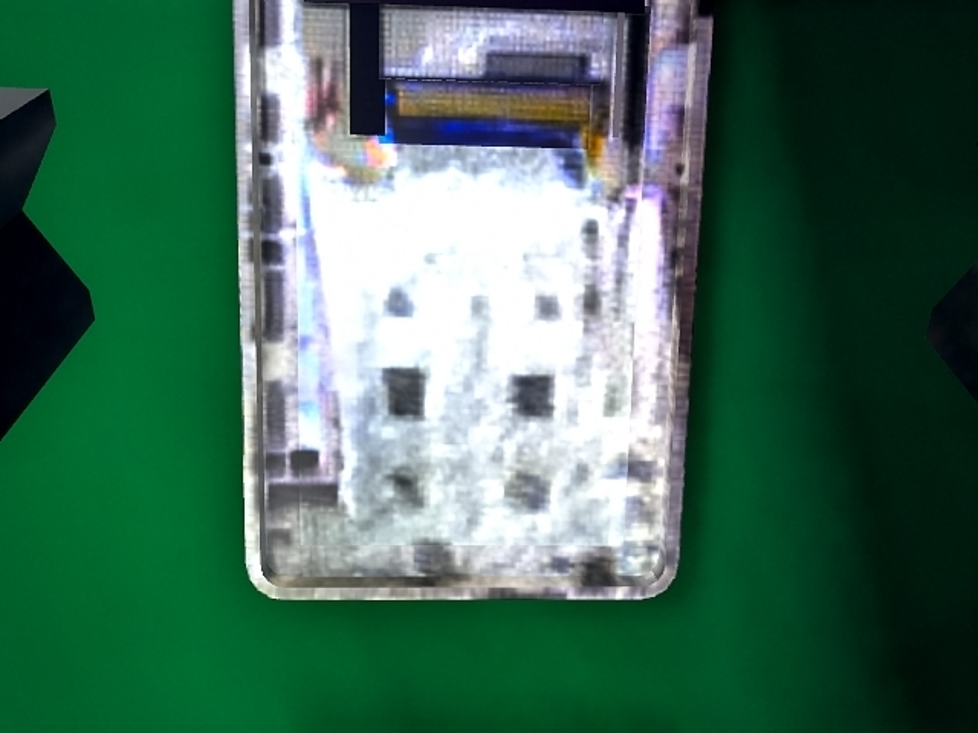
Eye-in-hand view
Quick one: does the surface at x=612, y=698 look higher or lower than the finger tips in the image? In the image, the surface at x=612, y=698 appears lower than the finger tips.
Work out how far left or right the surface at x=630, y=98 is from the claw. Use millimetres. With respect to the gripper tips, the lateral displacement of the surface at x=630, y=98 is 15 mm right.
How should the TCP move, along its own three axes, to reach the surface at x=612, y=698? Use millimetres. The hand-frame displacement from the fingertips to the surface at x=612, y=698 is 16 mm right, 85 mm down and 8 mm forward.
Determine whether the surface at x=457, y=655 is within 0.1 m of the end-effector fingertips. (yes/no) yes
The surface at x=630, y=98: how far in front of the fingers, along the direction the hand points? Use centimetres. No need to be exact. Looking down the gripper's axis, the fingertips are behind the surface at x=630, y=98 by 3 cm.
